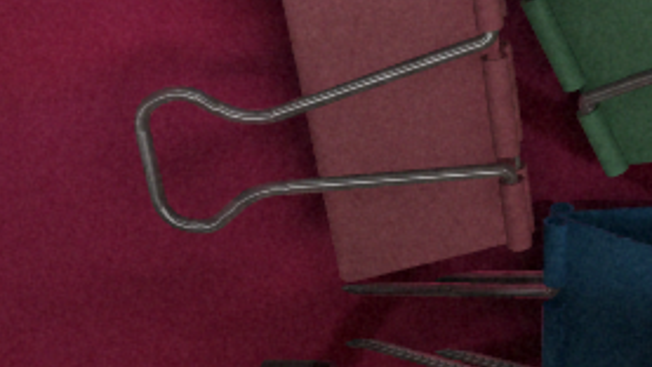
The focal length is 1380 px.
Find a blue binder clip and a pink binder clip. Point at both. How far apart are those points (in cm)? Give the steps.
Blue binder clip: pixel (639, 271), depth ≈ 14.5 cm
Pink binder clip: pixel (415, 55), depth ≈ 13.1 cm
Gap in the image plane ≈ 3.1 cm
Depth gap = 14.5 - 13.1 = 1.4 cm
Total distance = √(gap in the image plane² + depth gap²) = √(3.1² + 1.4²) = 3.4 cm
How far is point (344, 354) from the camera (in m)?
0.163
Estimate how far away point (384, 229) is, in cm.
13.8
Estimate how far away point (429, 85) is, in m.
0.133
